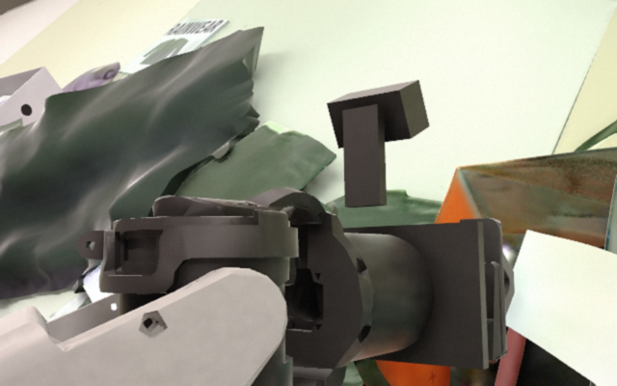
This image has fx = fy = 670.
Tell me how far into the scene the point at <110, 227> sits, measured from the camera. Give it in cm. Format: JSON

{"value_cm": 97.8}

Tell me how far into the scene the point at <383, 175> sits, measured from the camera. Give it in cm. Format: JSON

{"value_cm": 31.9}

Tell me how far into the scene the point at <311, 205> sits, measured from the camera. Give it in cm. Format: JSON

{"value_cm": 26.2}

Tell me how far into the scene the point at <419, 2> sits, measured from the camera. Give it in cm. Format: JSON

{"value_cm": 114.3}

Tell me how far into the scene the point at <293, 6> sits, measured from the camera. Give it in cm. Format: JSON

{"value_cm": 145.0}

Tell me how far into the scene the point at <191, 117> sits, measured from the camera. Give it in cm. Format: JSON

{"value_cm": 107.3}

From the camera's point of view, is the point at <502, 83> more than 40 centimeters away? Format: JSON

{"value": true}

